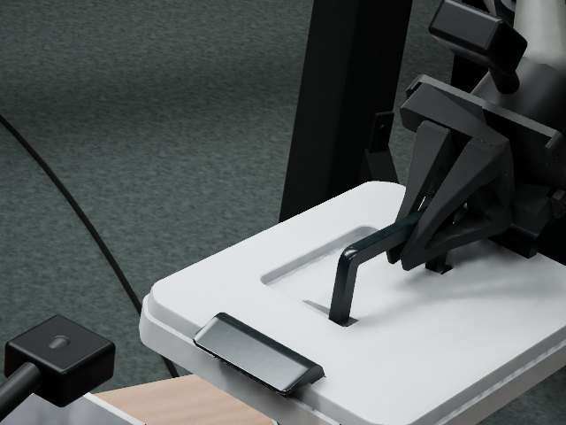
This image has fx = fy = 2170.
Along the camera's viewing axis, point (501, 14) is 1.30 m out.
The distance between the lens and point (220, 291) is 1.20 m.
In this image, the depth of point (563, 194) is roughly 1.25 m.
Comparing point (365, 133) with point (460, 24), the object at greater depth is point (365, 133).
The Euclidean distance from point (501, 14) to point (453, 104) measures 0.08 m.
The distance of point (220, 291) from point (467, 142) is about 0.17 m.
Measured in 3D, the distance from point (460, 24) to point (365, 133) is 1.29 m.
